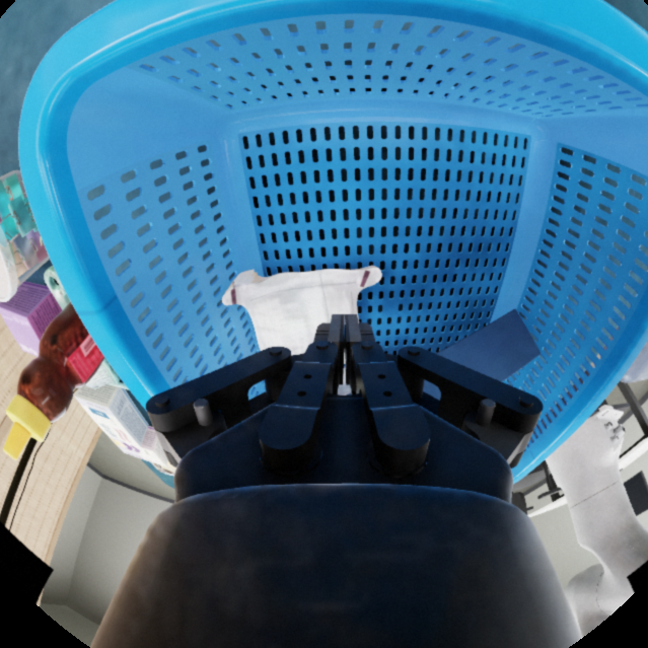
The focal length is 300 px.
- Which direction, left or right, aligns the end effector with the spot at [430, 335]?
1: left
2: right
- 2: right
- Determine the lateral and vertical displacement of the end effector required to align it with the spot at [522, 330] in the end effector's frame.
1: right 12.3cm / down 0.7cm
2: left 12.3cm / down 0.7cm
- 1: right 12.3cm / down 0.7cm
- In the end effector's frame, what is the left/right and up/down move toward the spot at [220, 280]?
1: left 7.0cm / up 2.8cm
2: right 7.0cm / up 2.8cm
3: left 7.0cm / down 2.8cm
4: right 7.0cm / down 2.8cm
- 1: left 7.0cm / up 2.8cm
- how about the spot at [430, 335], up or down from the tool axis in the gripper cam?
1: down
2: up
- 1: down
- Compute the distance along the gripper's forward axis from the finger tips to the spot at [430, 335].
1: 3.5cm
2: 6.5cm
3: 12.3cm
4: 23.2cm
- 2: 6.5cm
